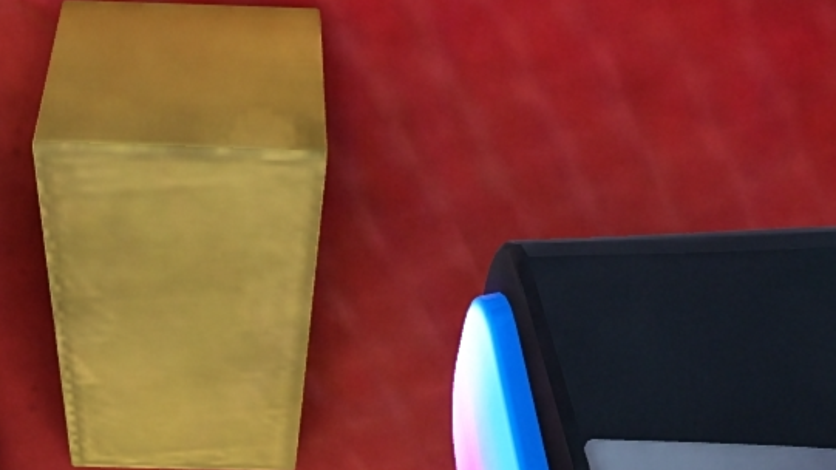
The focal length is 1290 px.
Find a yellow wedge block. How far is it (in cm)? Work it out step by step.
Pixel: (195, 255)
Edges: (43, 232), (317, 240)
Size in the image = √((317 − 43)² + (240 − 232)²) = 274 px
True size ≈ 2.9 cm
Distance from the camera = focal length × true size ÷ size in the image = 1290 × 2.9 ÷ 274 = 13.7 cm
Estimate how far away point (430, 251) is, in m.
0.161
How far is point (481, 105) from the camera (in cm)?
15.4
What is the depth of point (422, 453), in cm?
17.1
